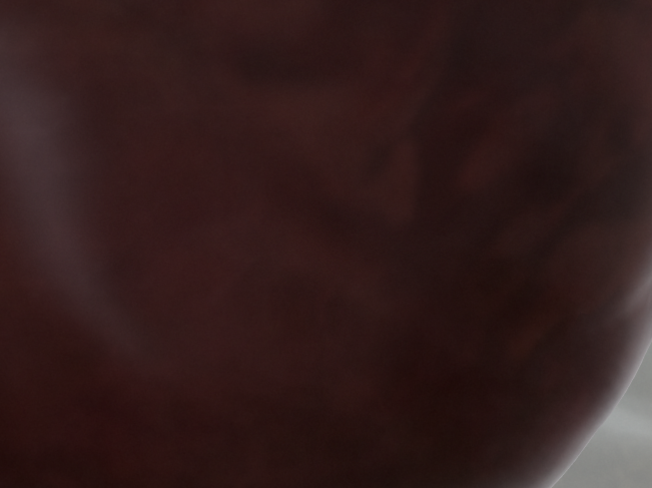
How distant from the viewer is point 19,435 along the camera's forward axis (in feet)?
0.20

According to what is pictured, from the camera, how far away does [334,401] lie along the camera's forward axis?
61mm

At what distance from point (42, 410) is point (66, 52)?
0.062 feet

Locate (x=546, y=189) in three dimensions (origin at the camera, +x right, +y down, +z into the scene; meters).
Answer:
(0.012, -0.003, 0.062)

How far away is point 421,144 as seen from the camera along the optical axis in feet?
0.19

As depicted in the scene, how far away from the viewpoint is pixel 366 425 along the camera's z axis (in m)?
0.06

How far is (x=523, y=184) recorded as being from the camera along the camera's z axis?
0.202 feet

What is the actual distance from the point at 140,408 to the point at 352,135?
18mm

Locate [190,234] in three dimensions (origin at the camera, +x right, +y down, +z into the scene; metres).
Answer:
(-0.007, 0.000, 0.056)

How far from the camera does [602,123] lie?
0.206 feet

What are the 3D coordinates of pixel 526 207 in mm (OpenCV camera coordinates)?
(11, -2, 62)

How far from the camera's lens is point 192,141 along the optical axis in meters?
0.06

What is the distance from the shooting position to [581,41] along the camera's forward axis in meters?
0.06

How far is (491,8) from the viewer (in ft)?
0.19

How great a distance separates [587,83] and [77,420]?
32 mm
